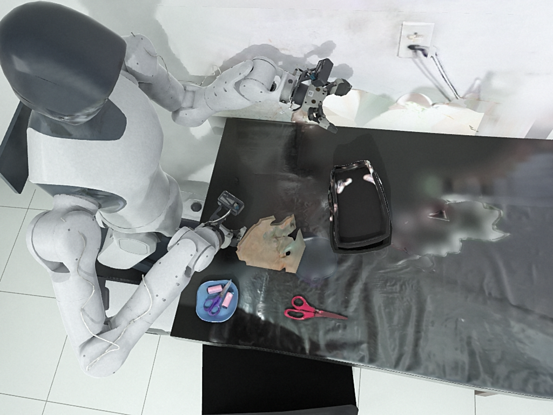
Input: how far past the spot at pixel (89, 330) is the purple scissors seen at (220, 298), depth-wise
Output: 0.37m.
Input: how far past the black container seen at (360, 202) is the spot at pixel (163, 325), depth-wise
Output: 0.46m.
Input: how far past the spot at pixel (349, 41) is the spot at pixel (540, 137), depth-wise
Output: 0.23m.
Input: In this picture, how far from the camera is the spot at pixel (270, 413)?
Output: 1.34m.
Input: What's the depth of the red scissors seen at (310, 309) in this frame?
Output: 1.35m.
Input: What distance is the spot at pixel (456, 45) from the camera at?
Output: 1.19m.
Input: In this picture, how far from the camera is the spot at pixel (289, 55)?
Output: 1.33m.
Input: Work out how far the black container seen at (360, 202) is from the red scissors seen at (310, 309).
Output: 0.35m.
